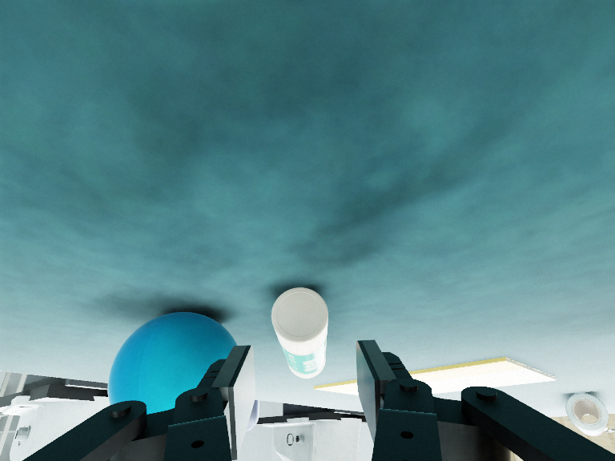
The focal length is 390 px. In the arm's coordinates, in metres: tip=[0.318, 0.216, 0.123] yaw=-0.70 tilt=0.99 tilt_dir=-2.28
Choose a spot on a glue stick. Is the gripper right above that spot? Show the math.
Glue stick: pixel (311, 362)
Where the gripper would land: (304, 272)
Offset right in the image ≈ 0.003 m
Offset up in the image ≈ -0.062 m
Image right, in the arm's axes = (cos(yaw), sin(yaw)) = (cos(-0.70), sin(-0.70)) = (0.765, -0.644)
Image up, in the arm's axes = (-sin(yaw), cos(yaw)) = (0.644, 0.765)
Move = offset right · image right + offset up · image up = 0.003 · (0.765, -0.644) + (-0.062) · (0.644, 0.765) = (-0.038, -0.049) m
Target = tip + move = (0.318, 0.216) + (-0.038, -0.049) = (0.280, 0.167) m
Distance to move = √((-0.038)² + (-0.049)²) = 0.062 m
Lined up (within 0.02 m)? 0.062 ≥ 0.02, so no
